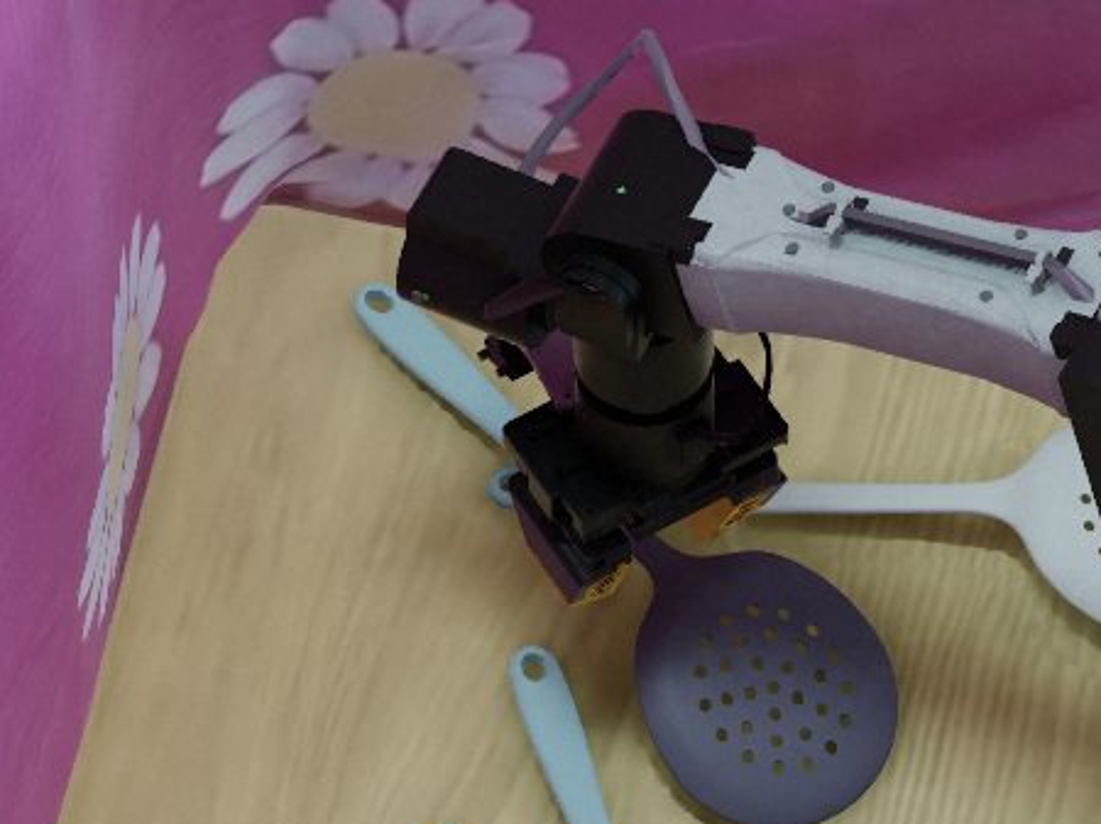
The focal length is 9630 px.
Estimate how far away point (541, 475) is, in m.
3.956
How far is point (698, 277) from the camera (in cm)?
378.6
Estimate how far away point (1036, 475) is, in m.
4.122
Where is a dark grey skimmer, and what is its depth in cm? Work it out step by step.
Pixel: (676, 729)
Edges: (636, 684), (890, 663)
Apparent span = sqrt((890 - 636)**2 + (684 - 663)**2) = 255 px
Real span ~ 11.2 cm
Distance from the camera = focal length * real span / apparent span = 9630 * 11.2 / 255 = 423.0 cm
